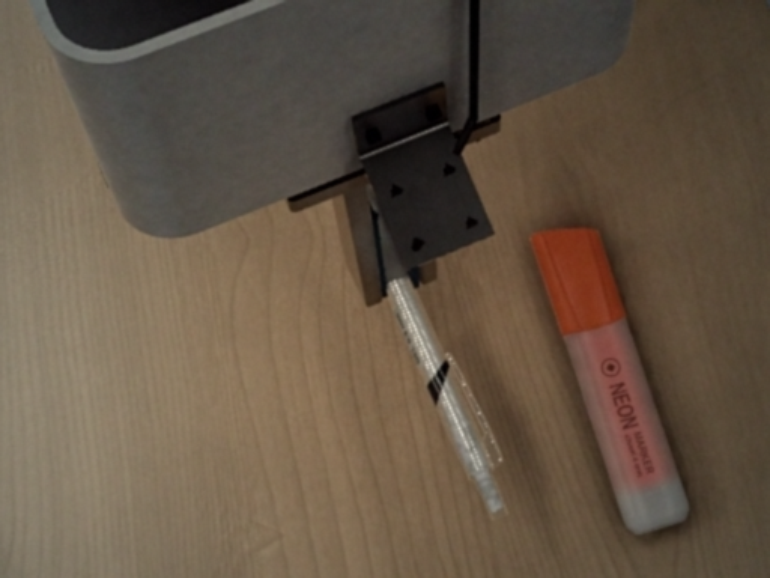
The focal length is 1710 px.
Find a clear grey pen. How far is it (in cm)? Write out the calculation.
Location: (432, 358)
Edges: (422, 375), (454, 360)
Apparent size = sqrt((454 - 422)**2 + (375 - 360)**2) = 35 px
True size ~ 1.2 cm
Depth = focal length * true size / apparent size = 1710 * 1.2 / 35 = 58.6 cm
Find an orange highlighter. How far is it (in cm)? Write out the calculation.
Location: (659, 500)
Edges: (595, 329), (661, 528)
Apparent size = sqrt((661 - 595)**2 + (528 - 329)**2) = 210 px
True size ~ 7.6 cm
Depth = focal length * true size / apparent size = 1710 * 7.6 / 210 = 61.9 cm
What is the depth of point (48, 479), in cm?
63.8
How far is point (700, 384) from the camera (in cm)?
63.6
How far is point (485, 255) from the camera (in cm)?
65.1
